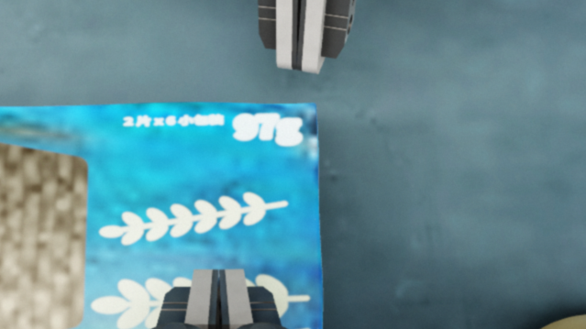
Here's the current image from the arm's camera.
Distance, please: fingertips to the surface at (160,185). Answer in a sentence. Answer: From the end effector fingertips to the surface at (160,185) it is 0.048 meters.
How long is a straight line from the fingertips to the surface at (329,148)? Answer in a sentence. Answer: The gap from the gripper tips to the surface at (329,148) is around 0.107 meters.
